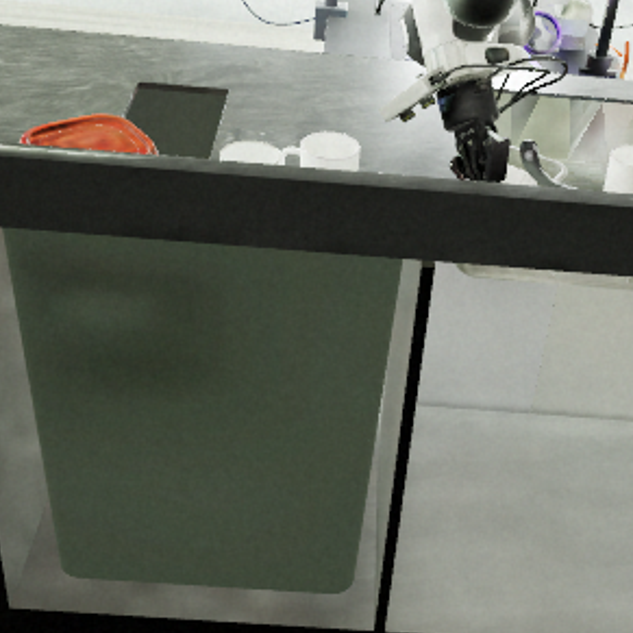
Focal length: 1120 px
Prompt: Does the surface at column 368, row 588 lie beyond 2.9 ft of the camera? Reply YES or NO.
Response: YES

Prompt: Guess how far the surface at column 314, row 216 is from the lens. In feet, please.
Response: 4.6 ft

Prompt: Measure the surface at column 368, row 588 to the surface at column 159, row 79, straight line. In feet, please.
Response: 3.1 ft

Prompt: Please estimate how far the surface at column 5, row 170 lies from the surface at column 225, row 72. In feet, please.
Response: 1.8 ft

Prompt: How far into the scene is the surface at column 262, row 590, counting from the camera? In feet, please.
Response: 6.4 ft

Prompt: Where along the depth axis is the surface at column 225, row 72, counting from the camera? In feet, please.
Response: 6.1 ft

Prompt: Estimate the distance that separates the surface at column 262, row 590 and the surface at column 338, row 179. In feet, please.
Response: 2.8 ft

